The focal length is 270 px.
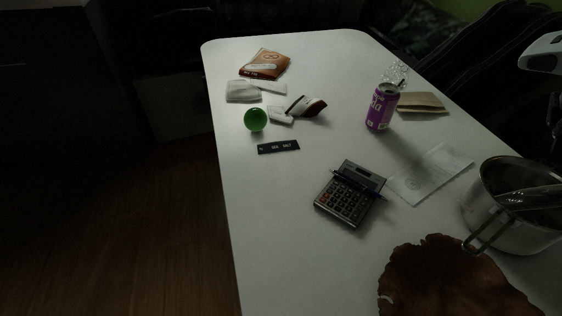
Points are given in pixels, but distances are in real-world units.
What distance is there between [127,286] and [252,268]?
96.8cm

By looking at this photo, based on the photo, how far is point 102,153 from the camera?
1642 millimetres

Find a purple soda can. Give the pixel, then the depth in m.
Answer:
(384, 95), 0.667 m

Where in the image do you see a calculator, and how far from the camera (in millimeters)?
(352, 203), 552 millimeters

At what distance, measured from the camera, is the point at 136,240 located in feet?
4.21

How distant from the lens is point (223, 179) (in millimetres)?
613

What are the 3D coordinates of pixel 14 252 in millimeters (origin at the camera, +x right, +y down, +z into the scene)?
(-1235, 439, 1230)

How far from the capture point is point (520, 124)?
1.01m

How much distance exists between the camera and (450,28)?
131.4 cm

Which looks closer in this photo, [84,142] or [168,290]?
[168,290]

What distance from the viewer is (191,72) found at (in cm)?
152.3

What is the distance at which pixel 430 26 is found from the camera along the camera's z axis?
140.9 cm

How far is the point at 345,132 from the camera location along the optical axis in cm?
74.1

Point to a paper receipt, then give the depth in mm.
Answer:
(437,168), 650 mm

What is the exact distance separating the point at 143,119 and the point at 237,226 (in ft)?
4.56

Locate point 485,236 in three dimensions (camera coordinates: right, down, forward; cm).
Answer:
(38.8, 14.9, 50.3)

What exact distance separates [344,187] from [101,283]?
3.844 ft

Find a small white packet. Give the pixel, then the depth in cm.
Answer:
(276,113), 78.3 cm

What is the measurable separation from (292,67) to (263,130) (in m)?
0.39

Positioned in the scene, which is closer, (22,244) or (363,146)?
(363,146)

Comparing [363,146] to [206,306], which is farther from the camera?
[206,306]
